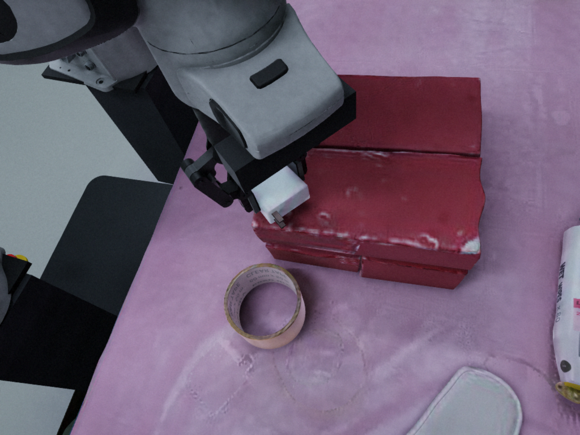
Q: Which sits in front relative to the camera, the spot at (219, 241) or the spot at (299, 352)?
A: Should be the spot at (299, 352).
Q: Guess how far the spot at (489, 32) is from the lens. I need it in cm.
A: Around 67.9 centimetres.
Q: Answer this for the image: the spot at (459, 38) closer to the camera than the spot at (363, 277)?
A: no
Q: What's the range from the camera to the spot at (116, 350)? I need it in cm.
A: The camera is 50.4 centimetres from the spot at (116, 350).
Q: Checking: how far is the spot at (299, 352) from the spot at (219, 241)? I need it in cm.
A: Roughly 18.5 centimetres.
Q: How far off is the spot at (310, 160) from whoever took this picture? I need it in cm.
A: About 47.4 centimetres.
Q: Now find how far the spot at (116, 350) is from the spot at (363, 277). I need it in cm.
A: Around 32.4 centimetres.
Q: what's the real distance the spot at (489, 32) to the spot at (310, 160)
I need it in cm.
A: Somewhere around 44.7 centimetres.
